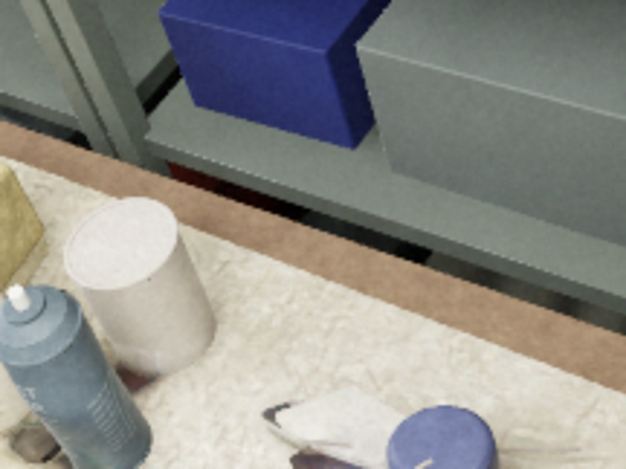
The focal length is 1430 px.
[request] Distance of the beige tub at pixel column 149, row 285 from the lens? Round it.
[reply] About 109 centimeters
[request] Report the depth value at the blue tub at pixel column 470, row 453. Round it.
[reply] About 95 centimeters
[request] Estimate how far from the lens the spot at pixel column 247, row 56 is. Round it.
[reply] About 130 centimeters
[request] What distance is the spot at pixel column 172, row 302 from the camera at? Round it.
[reply] About 111 centimeters
[request] What's the range from the camera to the spot at pixel column 195, row 131? Round it.
[reply] About 140 centimeters
[request] Work out how far the spot at pixel column 184, row 33 is from the camera's viewpoint. Round it.
[reply] About 133 centimeters
